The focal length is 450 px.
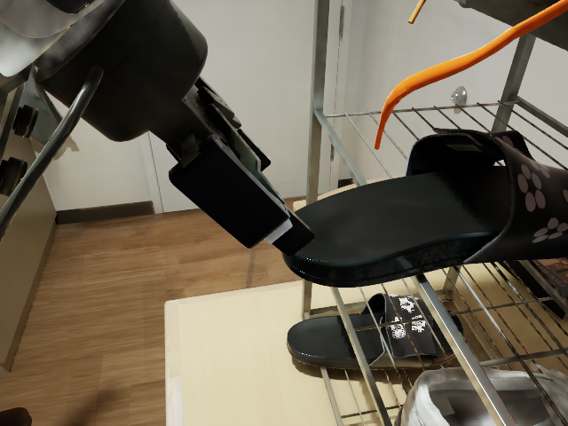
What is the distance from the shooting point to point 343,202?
0.374m

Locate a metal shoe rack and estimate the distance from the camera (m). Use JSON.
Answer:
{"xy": [494, 406], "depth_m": 0.258}

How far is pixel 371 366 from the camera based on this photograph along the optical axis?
0.719 metres

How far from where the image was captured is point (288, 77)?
2117 millimetres

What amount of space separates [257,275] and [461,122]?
1065 millimetres

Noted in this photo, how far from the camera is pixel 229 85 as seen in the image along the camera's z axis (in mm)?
2081

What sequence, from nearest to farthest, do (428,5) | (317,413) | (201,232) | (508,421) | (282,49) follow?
1. (508,421)
2. (317,413)
3. (428,5)
4. (282,49)
5. (201,232)

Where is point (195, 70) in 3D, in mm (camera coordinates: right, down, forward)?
(-43, -69, 218)

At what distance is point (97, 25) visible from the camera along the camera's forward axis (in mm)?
192

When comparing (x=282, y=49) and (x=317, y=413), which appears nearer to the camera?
(x=317, y=413)

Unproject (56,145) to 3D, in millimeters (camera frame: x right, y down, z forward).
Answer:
(-76, -23, 151)

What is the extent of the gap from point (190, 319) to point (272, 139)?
5.100 ft

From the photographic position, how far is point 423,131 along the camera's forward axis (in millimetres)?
1666

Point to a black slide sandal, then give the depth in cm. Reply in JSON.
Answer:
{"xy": [442, 189], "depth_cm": 39.1}

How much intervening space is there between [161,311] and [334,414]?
131.4 centimetres

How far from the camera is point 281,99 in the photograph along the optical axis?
217.4 centimetres

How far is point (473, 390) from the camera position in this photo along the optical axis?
1.457 feet

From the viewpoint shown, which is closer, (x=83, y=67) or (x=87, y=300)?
(x=83, y=67)

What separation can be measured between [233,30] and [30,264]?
129.9 centimetres
